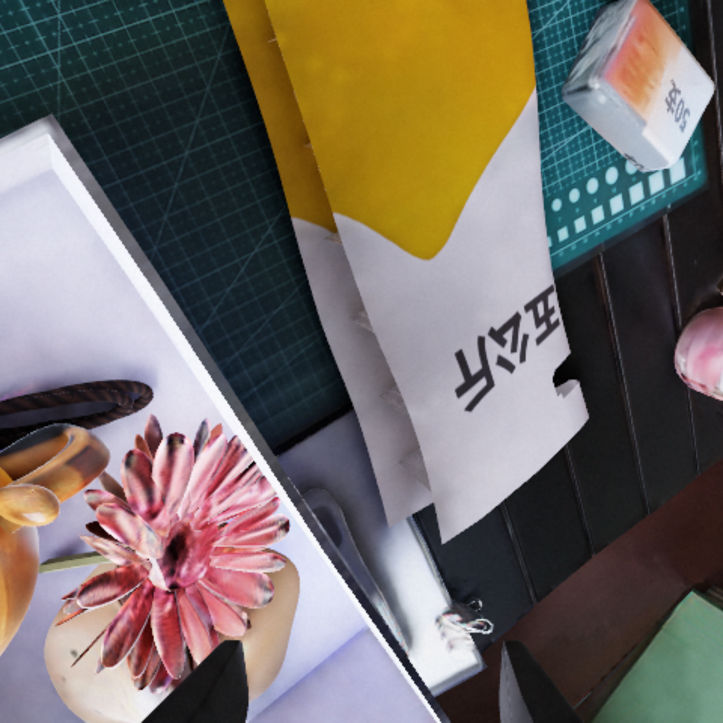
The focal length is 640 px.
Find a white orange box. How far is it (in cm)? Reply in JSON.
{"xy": [621, 70], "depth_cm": 32.0}
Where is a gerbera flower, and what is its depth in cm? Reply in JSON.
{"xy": [178, 616], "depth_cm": 23.5}
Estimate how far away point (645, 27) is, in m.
0.32
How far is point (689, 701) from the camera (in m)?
1.30
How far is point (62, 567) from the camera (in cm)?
25.9
